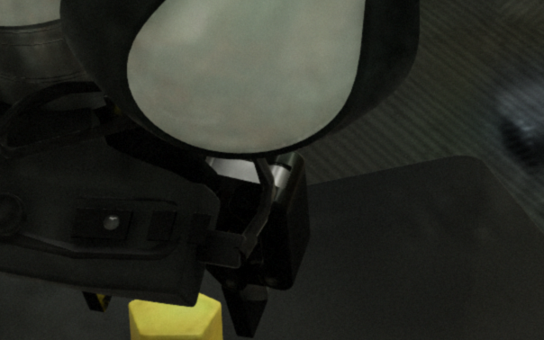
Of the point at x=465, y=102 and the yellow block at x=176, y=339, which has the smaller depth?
yellow block at x=176, y=339
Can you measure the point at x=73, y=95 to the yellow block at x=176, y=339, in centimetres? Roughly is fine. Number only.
19
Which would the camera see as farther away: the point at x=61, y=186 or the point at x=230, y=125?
point at x=61, y=186
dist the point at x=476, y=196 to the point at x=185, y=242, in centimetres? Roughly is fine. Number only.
38
